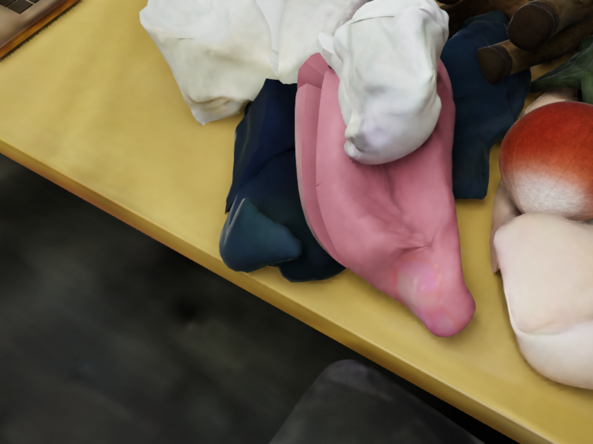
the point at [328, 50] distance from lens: 340 mm
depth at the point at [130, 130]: 468 mm
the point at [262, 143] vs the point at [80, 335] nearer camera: The point at [262, 143]
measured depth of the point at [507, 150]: 360 mm
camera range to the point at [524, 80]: 439 mm
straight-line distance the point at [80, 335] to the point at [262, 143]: 929 mm
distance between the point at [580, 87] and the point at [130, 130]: 331 mm
